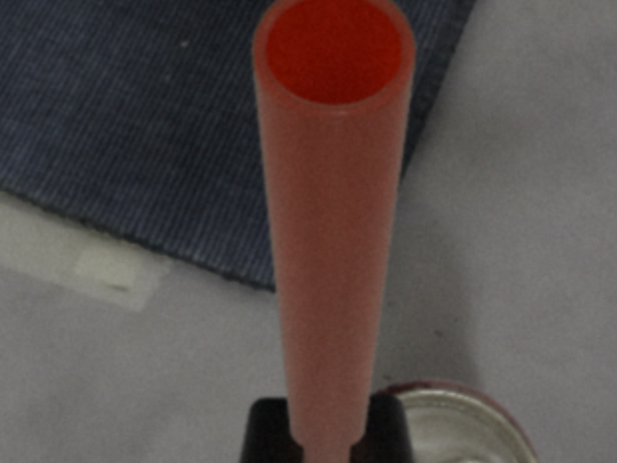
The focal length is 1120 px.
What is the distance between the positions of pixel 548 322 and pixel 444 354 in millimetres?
43

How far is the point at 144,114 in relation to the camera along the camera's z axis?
0.46 meters

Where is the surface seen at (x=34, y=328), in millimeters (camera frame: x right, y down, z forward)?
(-103, 36, 428)

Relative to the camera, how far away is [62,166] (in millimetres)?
449

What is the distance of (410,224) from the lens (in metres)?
0.45

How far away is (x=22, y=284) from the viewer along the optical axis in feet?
1.43

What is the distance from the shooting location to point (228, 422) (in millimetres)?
416

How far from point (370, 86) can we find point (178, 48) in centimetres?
41.6

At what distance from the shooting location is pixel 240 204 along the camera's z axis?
0.44m

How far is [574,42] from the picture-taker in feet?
1.57

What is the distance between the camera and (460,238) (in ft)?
1.46

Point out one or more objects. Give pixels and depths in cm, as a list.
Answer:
- red orange tube [314,78]: 6.5 cm

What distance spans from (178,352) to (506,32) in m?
0.20

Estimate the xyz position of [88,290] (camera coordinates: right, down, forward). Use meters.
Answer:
(-0.084, 0.022, 0.434)
